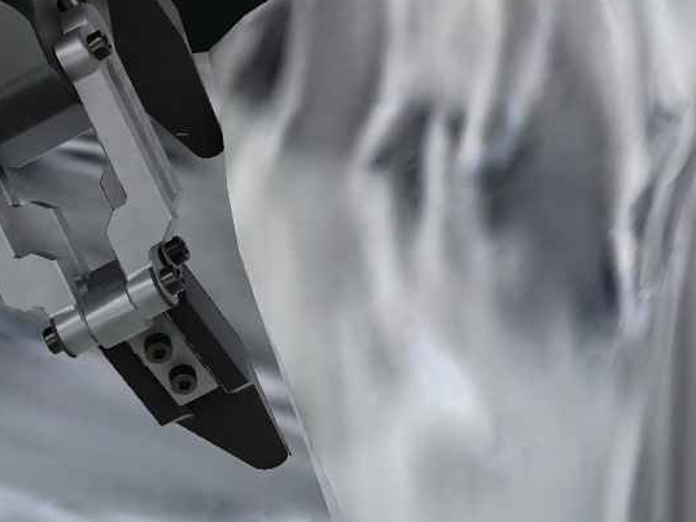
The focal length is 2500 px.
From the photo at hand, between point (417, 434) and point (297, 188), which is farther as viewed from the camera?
point (297, 188)

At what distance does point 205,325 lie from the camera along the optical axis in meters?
0.48

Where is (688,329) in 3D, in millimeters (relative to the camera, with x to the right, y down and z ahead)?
(61, 12, 450)

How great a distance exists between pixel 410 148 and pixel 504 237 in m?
0.04

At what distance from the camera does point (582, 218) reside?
0.51 m

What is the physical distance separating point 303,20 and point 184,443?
0.507 ft

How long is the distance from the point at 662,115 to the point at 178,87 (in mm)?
129

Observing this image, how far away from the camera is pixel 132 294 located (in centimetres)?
45.9

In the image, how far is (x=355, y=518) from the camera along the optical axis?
0.50 m

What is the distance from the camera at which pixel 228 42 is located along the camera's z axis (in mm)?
606

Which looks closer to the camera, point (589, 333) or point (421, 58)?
point (589, 333)

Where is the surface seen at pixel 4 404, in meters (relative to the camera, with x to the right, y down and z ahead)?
(-0.098, 0.041, 0.713)

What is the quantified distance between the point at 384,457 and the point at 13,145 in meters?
0.10

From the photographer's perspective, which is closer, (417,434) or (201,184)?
(417,434)

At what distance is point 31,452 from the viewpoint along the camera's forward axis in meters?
0.70

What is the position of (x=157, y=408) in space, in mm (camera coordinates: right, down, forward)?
(-37, 29, 491)

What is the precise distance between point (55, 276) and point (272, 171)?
0.350ft

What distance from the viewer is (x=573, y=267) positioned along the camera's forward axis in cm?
50.0

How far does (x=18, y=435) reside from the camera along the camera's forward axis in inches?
27.80

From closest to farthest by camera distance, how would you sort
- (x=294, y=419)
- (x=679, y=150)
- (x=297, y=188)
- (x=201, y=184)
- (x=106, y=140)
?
(x=106, y=140)
(x=679, y=150)
(x=297, y=188)
(x=294, y=419)
(x=201, y=184)

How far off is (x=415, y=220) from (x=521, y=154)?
27 millimetres

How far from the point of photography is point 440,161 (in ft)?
1.77

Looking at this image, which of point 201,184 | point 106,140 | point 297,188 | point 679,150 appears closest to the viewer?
point 106,140
